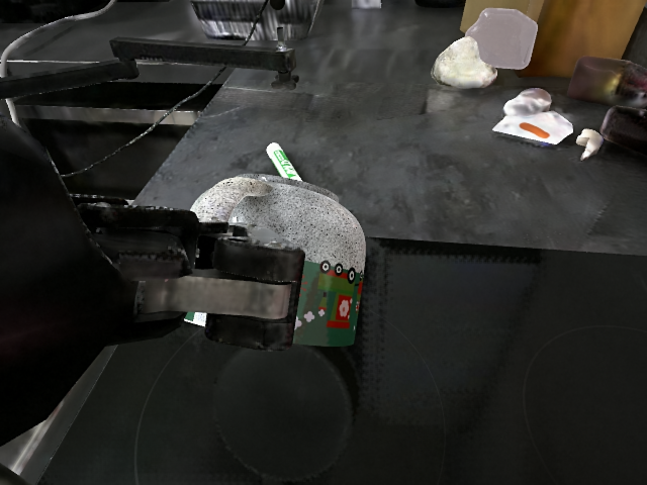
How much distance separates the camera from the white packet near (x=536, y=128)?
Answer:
about 22 in
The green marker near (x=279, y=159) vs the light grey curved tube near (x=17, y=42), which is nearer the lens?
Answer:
the green marker
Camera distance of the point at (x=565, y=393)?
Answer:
about 12 in
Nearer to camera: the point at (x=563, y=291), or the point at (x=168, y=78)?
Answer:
the point at (x=563, y=291)
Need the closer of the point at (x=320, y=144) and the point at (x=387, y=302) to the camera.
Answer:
the point at (x=387, y=302)
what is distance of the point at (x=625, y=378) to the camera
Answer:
about 12 in
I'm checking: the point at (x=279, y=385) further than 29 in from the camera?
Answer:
no
